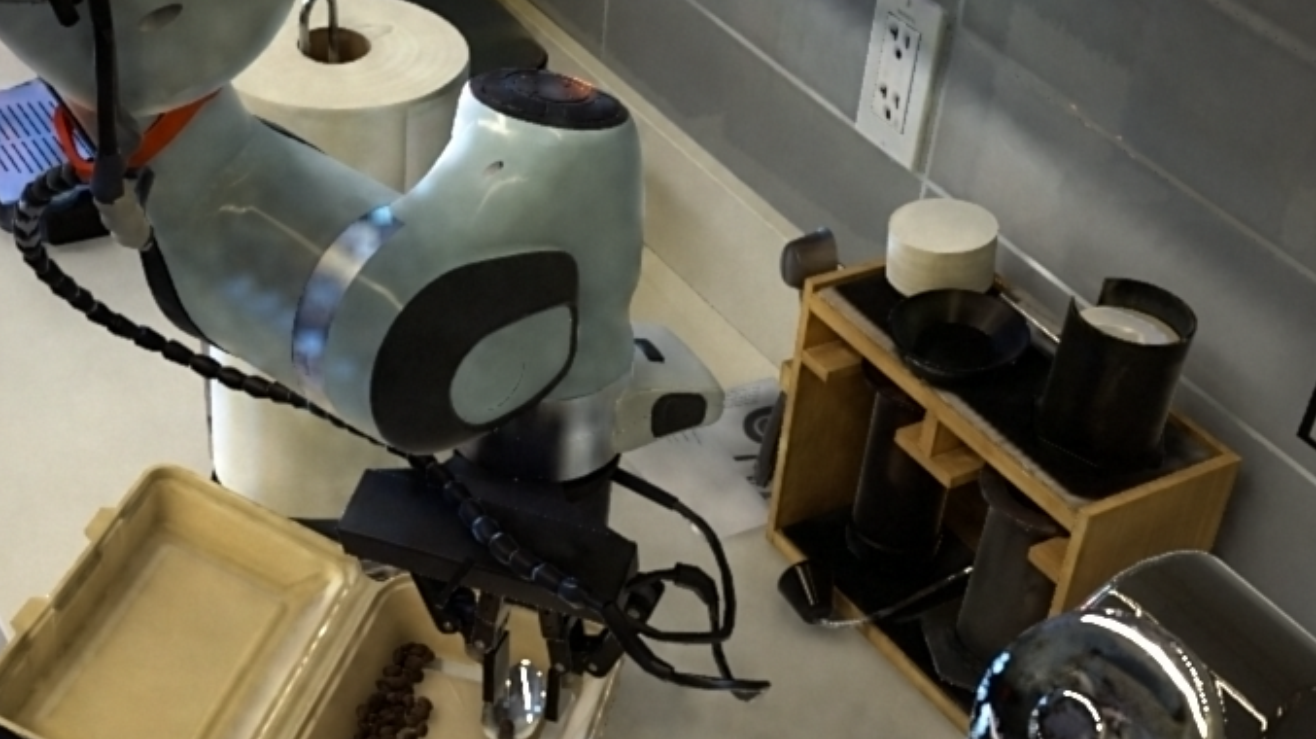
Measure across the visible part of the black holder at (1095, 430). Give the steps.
Physical span ~ 10.9 cm
Edge pixels: (1086, 474), (1135, 280)
Span in pixels = sqrt((1135 - 1086)**2 + (474 - 280)**2) = 200 px
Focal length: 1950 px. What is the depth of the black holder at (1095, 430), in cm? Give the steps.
Distance from the camera = focal length * physical span / span in pixels = 1950 * 10.9 / 200 = 106.3 cm
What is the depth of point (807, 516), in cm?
129.8
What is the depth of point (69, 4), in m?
0.525
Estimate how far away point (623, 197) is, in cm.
82.9
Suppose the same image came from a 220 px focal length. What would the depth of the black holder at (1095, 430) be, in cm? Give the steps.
Distance from the camera = focal length * physical span / span in pixels = 220 * 10.9 / 200 = 12.0 cm
